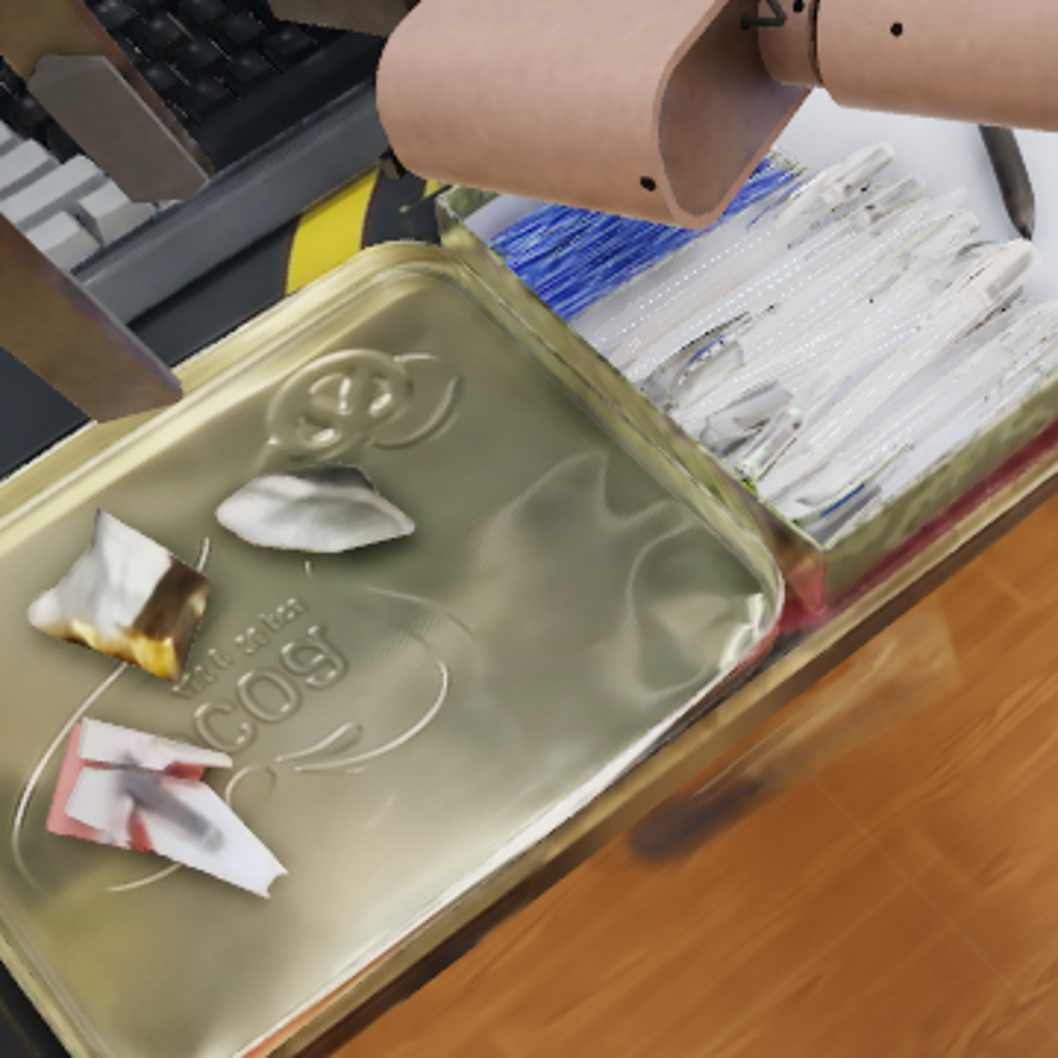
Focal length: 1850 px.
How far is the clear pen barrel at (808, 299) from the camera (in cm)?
66.3
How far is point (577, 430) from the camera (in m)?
0.637
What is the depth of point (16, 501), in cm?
63.2
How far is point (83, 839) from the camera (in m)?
0.566
